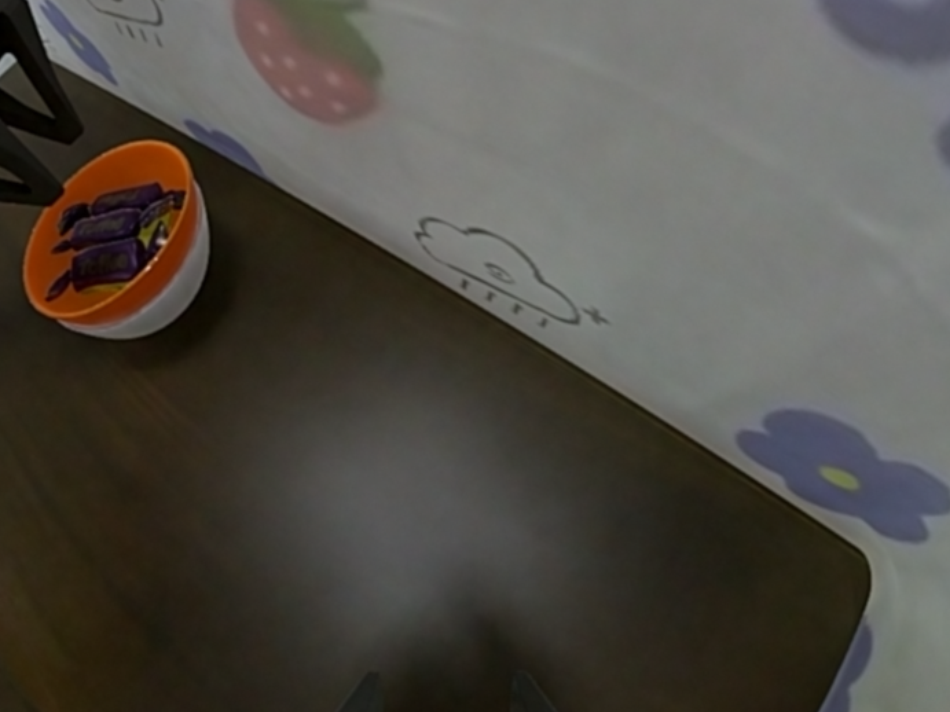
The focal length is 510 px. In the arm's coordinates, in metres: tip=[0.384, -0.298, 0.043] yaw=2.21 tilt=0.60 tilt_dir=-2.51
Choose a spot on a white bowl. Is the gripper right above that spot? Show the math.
White bowl: pixel (176, 298)
Going straight down, the gripper lands at: (444, 611)
Error right in the picture: about -0.145 m
Error up in the picture: about 0.153 m
Picture right, in the arm's axes = (cos(yaw), sin(yaw)) = (cos(2.21), sin(2.21)) = (-0.597, 0.803)
Picture up, in the arm's axes = (-sin(yaw), cos(yaw)) = (-0.803, -0.597)
Move = error right * picture right + error up * picture up = -0.145 * (-0.597, 0.803) + 0.153 * (-0.803, -0.597) = (-0.036, -0.208) m
Goal = tip + move = (0.384, -0.298) + (-0.036, -0.208) = (0.348, -0.506) m
Length of the move = sqrt((-0.036)^2 + (-0.208)^2) = 0.211 m
Lined up (within 0.02 m)? 0.211 >= 0.02, so no
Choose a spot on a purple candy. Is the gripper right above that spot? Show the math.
Purple candy: pixel (95, 227)
Going straight down, the gripper lands at: (444, 611)
Error right in the picture: about -0.197 m
Error up in the picture: about 0.185 m
Picture right, in the arm's axes = (cos(yaw), sin(yaw)) = (cos(2.21), sin(2.21)) = (-0.597, 0.803)
Picture up, in the arm's axes = (-sin(yaw), cos(yaw)) = (-0.803, -0.597)
Move = error right * picture right + error up * picture up = -0.197 * (-0.597, 0.803) + 0.185 * (-0.803, -0.597) = (-0.031, -0.269) m
Goal = tip + move = (0.384, -0.298) + (-0.031, -0.269) = (0.353, -0.567) m
Length of the move = sqrt((-0.031)^2 + (-0.269)^2) = 0.271 m
Lined up (within 0.02 m)? 0.271 >= 0.02, so no
